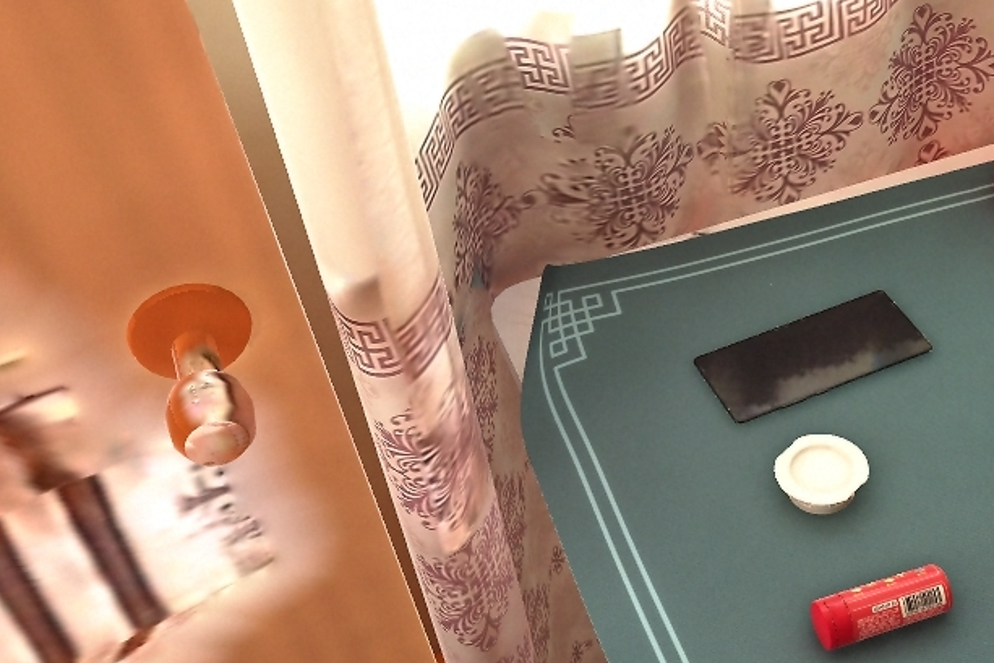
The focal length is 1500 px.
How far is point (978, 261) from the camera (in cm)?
128.3
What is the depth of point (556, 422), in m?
1.18
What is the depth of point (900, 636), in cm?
101.5
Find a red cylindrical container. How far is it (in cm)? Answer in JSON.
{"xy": [874, 605], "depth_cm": 99.8}
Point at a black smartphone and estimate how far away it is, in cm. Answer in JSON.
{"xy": [821, 368], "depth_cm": 119.9}
